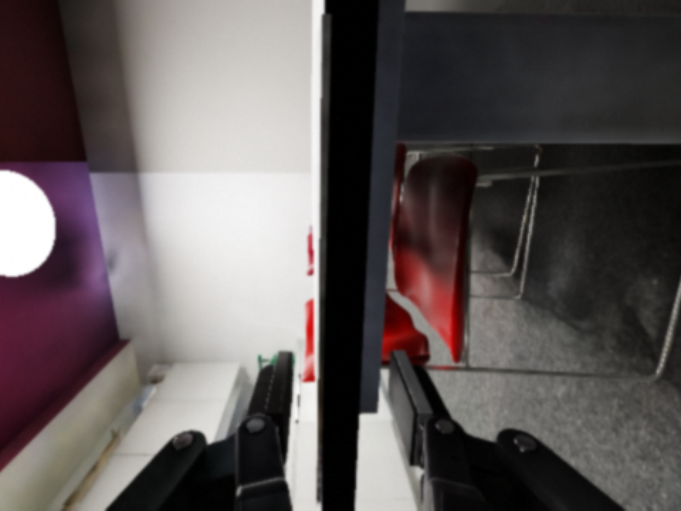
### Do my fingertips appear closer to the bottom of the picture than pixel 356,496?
No.

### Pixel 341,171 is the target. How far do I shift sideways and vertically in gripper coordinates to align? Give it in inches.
Right by 0.1 in; up by 3.3 in.

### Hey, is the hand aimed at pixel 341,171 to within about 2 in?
No.

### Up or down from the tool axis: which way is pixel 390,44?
Up.

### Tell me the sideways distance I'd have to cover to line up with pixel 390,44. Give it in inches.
Right by 1.7 in.

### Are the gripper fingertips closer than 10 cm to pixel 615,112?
No.

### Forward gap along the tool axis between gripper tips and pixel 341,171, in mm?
61 mm.

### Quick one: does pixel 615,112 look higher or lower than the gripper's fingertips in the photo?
Higher.

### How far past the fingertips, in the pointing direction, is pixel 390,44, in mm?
141 mm.

